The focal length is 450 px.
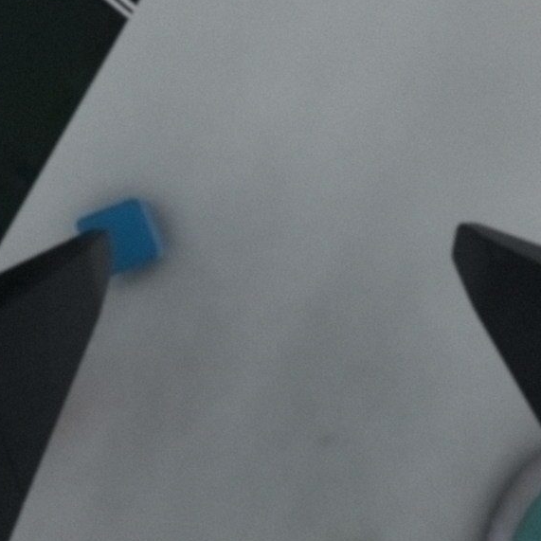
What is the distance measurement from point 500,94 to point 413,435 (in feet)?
0.527

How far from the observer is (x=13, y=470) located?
78 millimetres

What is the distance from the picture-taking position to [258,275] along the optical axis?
0.668 feet

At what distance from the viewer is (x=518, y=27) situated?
0.651 feet

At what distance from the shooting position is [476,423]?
0.223 m

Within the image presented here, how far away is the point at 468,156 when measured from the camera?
0.205 metres

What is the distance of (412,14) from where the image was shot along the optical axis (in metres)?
0.193

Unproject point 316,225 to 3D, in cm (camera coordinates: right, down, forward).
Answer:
(1.9, -2.4, 20.3)

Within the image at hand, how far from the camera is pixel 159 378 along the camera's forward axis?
206 millimetres

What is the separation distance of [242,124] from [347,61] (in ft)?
0.185

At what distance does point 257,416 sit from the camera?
8.39 inches

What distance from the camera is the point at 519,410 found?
22.4 centimetres

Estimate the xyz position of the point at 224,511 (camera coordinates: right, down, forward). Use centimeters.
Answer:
(-2.3, 10.1, 21.8)

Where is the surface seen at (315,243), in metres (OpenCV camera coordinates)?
(0.019, -0.016, 0.204)
